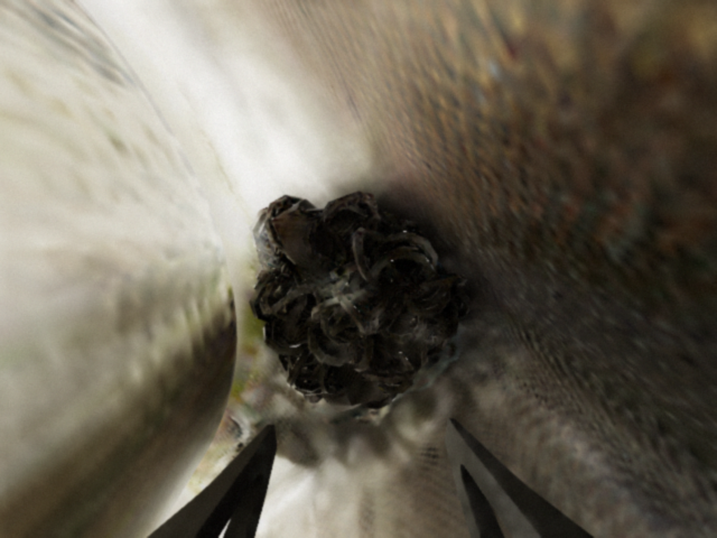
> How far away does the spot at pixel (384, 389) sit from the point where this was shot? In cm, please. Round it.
12
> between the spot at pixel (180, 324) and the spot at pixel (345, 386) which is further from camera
spot at pixel (345, 386)
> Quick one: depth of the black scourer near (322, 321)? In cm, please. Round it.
11
